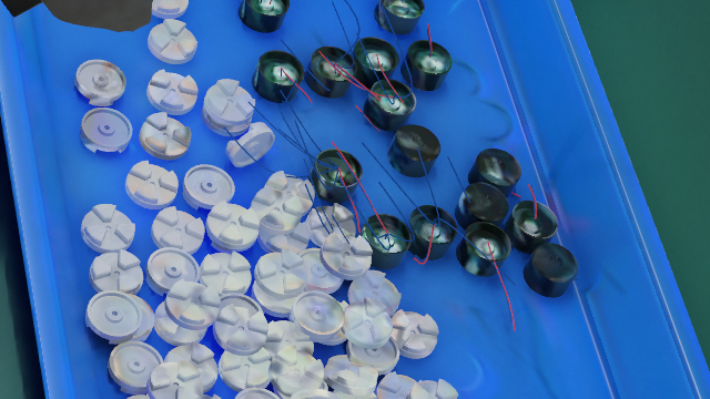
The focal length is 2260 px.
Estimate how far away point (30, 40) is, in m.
0.880
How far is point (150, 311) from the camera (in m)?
0.820
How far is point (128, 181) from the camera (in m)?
0.859
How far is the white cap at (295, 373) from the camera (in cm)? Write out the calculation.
Actual size ≈ 2.0 cm
Edges: (272, 360), (319, 386)
Size in the image = √((319 - 272)² + (386 - 360)²) = 54 px
Distance from the camera = focal length × actual size / size in the image = 2260 × 2.0 / 54 = 83.7 cm
